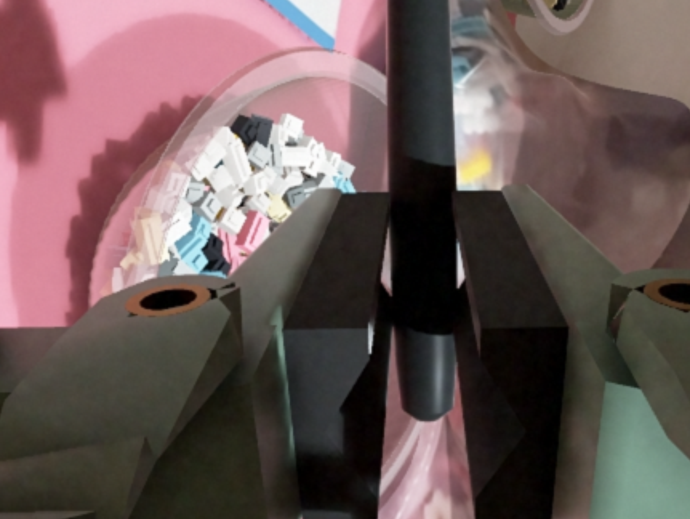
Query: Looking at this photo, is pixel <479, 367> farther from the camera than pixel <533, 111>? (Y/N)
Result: N
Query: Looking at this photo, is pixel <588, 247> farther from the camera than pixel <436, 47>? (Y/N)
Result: N
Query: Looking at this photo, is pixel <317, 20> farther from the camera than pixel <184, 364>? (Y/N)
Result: Y
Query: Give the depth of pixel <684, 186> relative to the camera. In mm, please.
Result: About 328 mm
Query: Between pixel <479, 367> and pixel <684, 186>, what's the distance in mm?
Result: About 302 mm
